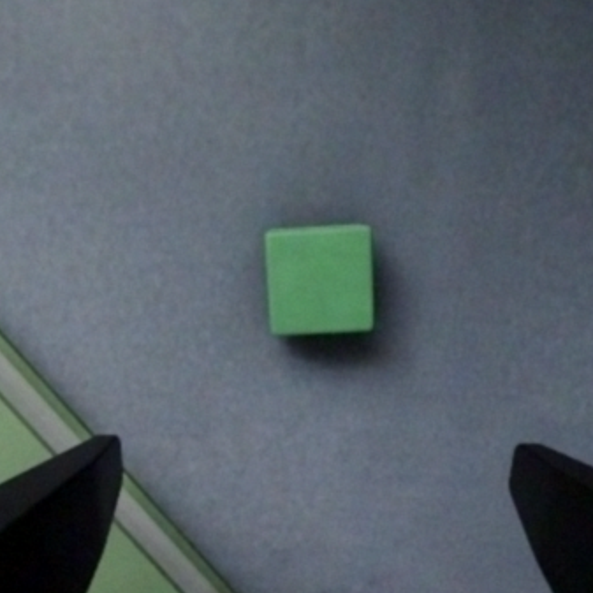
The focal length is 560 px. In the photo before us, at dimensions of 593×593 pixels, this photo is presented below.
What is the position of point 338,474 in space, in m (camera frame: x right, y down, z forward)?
(0.012, 0.056, 0.173)

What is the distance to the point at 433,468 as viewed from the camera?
0.17 m

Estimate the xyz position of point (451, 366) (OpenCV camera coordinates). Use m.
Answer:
(0.045, 0.022, 0.169)

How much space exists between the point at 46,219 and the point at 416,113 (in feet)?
0.35

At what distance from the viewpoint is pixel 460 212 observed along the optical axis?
163 mm

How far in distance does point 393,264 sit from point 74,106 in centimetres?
9.9

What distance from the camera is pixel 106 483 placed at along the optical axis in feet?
0.31

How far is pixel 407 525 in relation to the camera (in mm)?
176

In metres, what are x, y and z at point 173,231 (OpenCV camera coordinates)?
(-0.036, -0.018, 0.161)

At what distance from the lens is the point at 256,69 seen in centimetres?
15.6

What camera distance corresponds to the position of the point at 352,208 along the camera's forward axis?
16.2 centimetres

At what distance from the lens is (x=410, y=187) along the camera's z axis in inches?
6.36

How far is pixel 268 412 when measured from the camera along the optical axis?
169 mm

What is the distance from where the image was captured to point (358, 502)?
17.4 cm
